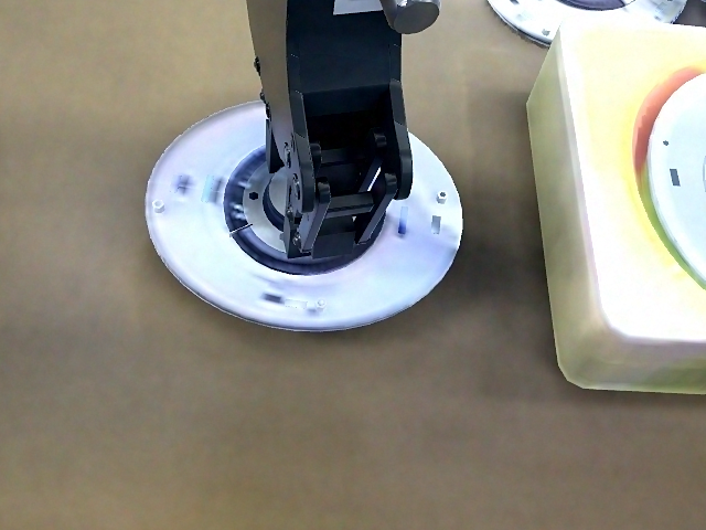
the spot at <320, 309> depth estimate: 262 millimeters
true distance the spot at <206, 240> to the spot at <477, 228>: 95 millimeters
the spot at <206, 240> camera distance: 272 millimeters
